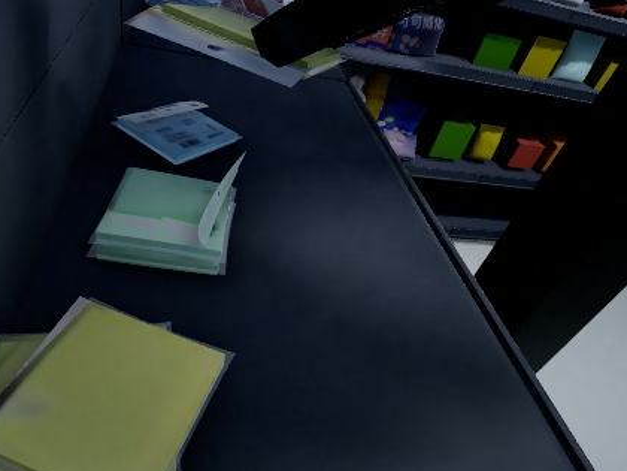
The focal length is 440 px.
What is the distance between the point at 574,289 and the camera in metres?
0.772

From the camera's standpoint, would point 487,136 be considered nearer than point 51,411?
No

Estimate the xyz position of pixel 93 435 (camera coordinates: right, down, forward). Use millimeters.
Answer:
(-86, 78, 165)

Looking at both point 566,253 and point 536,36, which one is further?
point 536,36

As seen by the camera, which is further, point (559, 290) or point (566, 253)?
point (559, 290)

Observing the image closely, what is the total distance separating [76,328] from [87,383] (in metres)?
0.030

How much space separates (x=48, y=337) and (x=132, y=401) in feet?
0.182

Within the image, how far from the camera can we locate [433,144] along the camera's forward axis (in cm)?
183.3

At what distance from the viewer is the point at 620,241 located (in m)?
0.705

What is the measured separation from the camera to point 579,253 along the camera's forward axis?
0.708 meters

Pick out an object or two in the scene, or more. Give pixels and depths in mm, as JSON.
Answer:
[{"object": "blue note pack", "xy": [187, 124], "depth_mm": 408}, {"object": "yellow note pack", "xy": [141, 377], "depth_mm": 188}, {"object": "blue bag", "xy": [393, 112], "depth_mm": 1762}, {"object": "green note pack", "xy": [188, 262], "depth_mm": 274}]

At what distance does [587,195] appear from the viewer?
0.691m

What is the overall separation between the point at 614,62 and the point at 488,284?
1.432 meters

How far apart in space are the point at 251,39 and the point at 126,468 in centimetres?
23.5

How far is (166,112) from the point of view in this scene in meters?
0.394

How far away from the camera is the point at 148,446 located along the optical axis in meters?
0.167

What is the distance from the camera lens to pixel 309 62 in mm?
266

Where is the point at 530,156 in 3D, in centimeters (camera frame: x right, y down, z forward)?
(94.3, -34.6, 197.2)
